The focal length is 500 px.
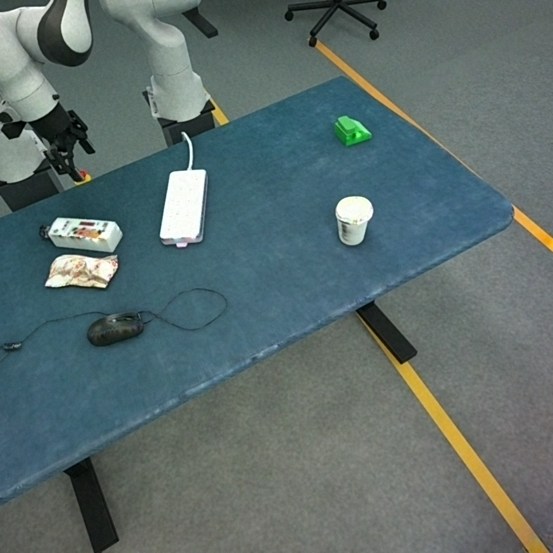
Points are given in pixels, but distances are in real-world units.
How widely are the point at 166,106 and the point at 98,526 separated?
123.8 cm

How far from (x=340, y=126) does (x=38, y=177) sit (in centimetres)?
84.8

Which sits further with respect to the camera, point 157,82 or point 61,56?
point 157,82

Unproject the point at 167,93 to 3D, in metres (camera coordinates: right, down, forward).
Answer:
(-0.311, -0.521, 1.422)

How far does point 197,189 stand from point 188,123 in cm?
33.3

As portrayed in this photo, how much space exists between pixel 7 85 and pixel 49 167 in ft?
1.66

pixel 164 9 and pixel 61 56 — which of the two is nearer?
pixel 61 56

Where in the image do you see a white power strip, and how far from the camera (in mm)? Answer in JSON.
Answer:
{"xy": [190, 218], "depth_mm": 1203}

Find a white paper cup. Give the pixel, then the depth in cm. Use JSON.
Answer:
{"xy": [353, 238], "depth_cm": 112.1}

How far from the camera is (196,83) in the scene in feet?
4.78

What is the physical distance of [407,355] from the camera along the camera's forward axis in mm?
1704

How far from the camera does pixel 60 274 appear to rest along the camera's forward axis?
44.84 inches

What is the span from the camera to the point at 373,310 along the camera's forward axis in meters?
1.82

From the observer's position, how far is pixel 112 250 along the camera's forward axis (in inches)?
46.86

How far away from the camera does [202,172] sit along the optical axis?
130.0 cm

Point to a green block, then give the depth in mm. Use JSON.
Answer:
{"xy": [346, 132], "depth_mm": 1327}

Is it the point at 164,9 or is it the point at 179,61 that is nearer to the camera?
the point at 164,9

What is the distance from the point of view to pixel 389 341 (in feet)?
5.71

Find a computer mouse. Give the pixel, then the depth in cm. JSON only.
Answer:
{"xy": [112, 325], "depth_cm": 102.3}

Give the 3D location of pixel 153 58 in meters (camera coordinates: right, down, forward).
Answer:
(-0.332, -0.586, 1.347)

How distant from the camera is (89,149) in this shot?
114.3 cm
